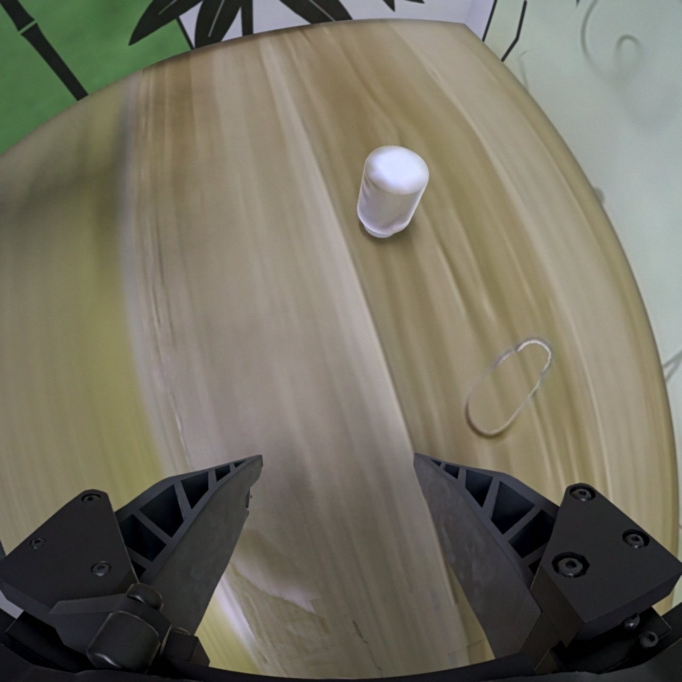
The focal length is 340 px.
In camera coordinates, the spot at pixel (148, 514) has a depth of 0.06 m.
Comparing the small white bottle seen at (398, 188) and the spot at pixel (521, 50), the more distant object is the spot at pixel (521, 50).
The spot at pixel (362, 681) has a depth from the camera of 0.02 m.
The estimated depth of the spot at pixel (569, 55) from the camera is 0.18 m.
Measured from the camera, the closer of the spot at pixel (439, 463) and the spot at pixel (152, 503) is the spot at pixel (152, 503).
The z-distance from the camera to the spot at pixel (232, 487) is 0.08 m.
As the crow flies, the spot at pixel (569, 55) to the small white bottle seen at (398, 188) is 0.25 m.
